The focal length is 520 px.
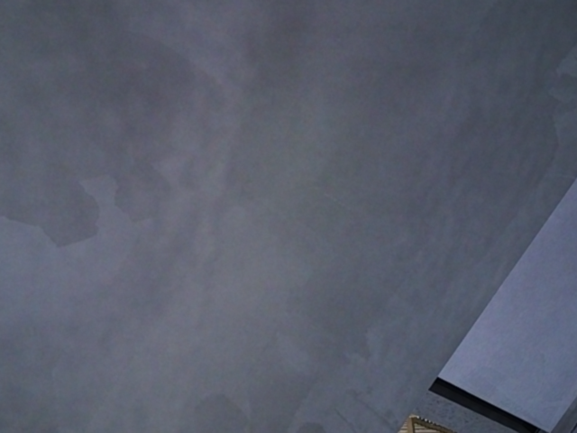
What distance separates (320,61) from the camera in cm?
13.6

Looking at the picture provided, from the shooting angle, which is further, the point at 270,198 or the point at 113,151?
the point at 270,198

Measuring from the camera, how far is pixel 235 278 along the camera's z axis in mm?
148

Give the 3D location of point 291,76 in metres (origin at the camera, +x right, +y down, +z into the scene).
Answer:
(0.001, -0.036, 0.134)

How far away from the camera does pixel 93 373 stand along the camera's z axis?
0.14m

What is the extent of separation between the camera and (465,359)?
734mm

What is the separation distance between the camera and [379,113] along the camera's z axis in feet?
0.49

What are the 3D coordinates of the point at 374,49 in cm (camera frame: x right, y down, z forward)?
(2.4, -4.6, 14.2)

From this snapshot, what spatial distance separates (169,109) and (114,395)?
0.08m

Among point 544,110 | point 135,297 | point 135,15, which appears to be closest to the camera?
point 135,15

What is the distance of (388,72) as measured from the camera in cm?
14.7

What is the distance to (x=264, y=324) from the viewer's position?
0.518ft

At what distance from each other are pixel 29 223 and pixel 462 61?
0.420ft

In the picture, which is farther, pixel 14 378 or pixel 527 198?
pixel 527 198

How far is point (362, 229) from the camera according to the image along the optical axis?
0.16 meters

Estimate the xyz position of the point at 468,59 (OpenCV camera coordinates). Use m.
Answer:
(0.054, -0.047, 0.158)

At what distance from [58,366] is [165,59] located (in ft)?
0.27

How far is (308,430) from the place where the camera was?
0.599 ft

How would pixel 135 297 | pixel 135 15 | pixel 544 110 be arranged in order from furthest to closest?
pixel 544 110
pixel 135 297
pixel 135 15

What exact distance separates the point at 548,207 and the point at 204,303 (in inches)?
5.37

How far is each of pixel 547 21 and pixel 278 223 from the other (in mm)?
108

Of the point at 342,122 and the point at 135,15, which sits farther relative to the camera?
the point at 342,122

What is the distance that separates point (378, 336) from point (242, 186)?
0.08 metres
